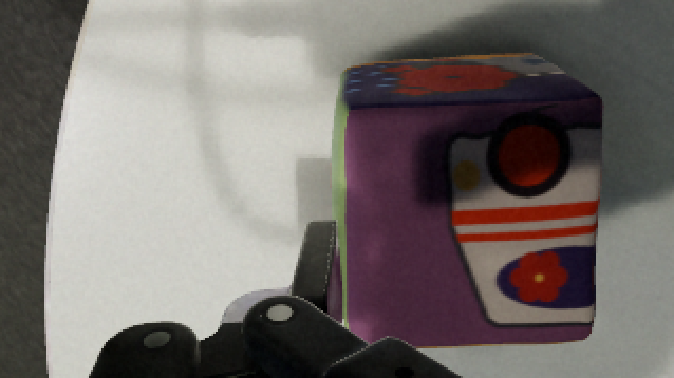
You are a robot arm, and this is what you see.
in the cam frame, jaws up or down toward the multicolored toy cube near (x=434, y=254)
I'd say down.

How far is the fingertip position from the surface at (x=554, y=167)? Round it.
About 0.03 m straight-line.

Give the distance from the end effector fingertips to the surface at (x=322, y=165). Round it.
The gap is 0.12 m.

In the approach direction, what's the distance between the fingertips and the multicolored toy cube near (x=434, y=254)? Round it.
Close to 0.02 m.

What direction, left or right, puts the gripper in line with the multicolored toy cube near (x=434, y=254)?
Left, that's it.

Quick sanity check: is the surface at (x=292, y=119) closer than 0.3 m to the end effector tips?
yes

